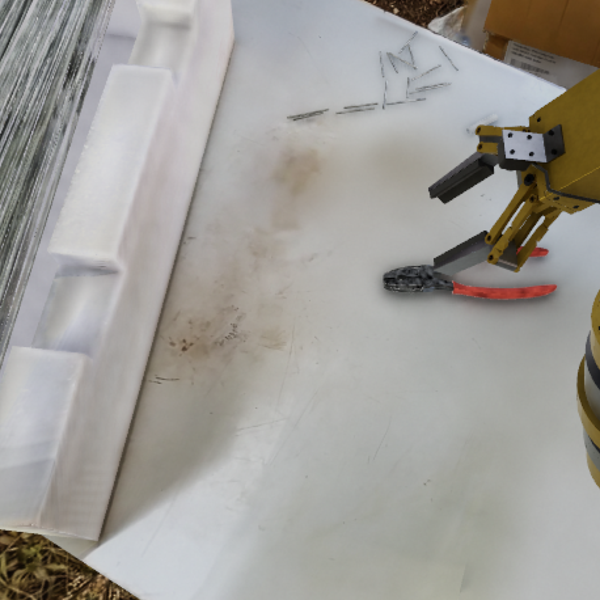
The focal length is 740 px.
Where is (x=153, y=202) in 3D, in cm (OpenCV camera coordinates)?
(-14.0, -9.4, 71.8)

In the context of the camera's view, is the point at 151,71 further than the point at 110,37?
No

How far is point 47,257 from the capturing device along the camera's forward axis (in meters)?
0.800

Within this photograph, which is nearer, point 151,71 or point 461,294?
point 151,71

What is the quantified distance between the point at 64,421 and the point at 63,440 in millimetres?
15

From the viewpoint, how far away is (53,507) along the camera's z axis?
57.4cm

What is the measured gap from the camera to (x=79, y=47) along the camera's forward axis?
2.355ft

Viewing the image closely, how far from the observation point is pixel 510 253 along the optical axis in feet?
2.025

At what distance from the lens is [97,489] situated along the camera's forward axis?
0.689m

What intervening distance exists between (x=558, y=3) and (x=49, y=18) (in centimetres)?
109.5

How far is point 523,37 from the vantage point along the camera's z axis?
1.519 metres

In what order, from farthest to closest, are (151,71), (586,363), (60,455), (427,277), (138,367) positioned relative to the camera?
1. (427,277)
2. (138,367)
3. (151,71)
4. (60,455)
5. (586,363)

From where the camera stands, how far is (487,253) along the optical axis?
637mm

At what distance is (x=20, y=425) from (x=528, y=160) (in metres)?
0.441

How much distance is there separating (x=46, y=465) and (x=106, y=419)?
12.4cm

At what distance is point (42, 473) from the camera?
1.832ft

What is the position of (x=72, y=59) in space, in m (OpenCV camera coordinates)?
(-0.215, -0.228, 0.710)
